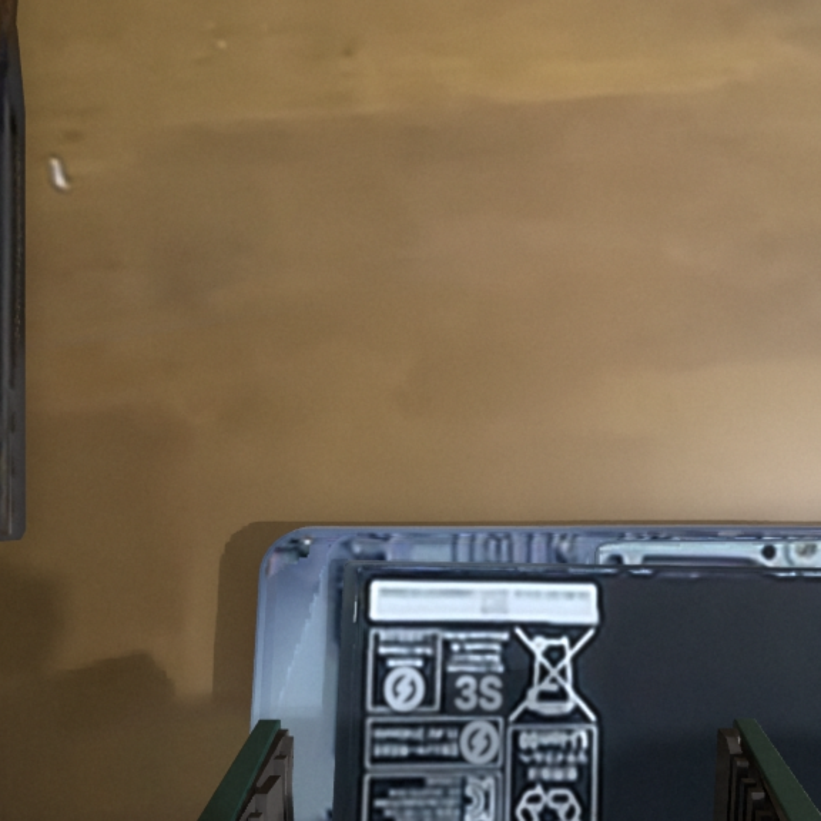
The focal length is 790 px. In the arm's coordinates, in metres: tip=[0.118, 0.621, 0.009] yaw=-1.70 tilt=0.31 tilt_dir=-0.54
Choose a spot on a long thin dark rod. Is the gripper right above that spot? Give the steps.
Long thin dark rod: at (7, 215)
Going straight down, the gripper lands at: (485, 725)
Gap right in the image ≈ -0.120 m
Gap up in the image ≈ 0.124 m
Image right, in the arm's axes = (cos(yaw), sin(yaw)) = (cos(-1.70), sin(-1.70)) = (-0.129, -0.992)
Image up, in the arm's axes = (-sin(yaw), cos(yaw)) = (0.992, -0.129)
Move = gap right × image right + gap up × image up = -0.120 × (-0.129, -0.992) + 0.124 × (0.992, -0.129) = (0.138, 0.103) m
New position = tip + move = (0.118, 0.621) + (0.138, 0.103) = (0.256, 0.724) m
Length of the move = √(0.138² + 0.103²) = 0.172 m
Lined up (within 0.02 m)? 0.172 ≥ 0.02, so no
